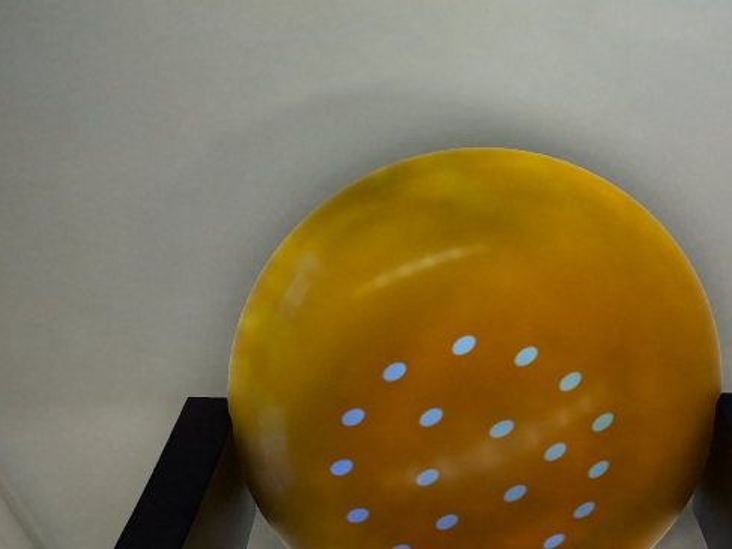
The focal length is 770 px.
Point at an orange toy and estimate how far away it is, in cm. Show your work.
Location: (586, 325)
Opposite edges: (231, 348), (719, 348)
Size in pixels = 719 − 231 = 488 px
Physical size ≈ 6.6 cm
Depth = focal length × physical size / size in pixels = 770 × 6.6 / 488 = 10.4 cm
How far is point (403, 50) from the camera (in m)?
0.119
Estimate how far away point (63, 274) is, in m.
0.129
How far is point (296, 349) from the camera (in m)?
0.097
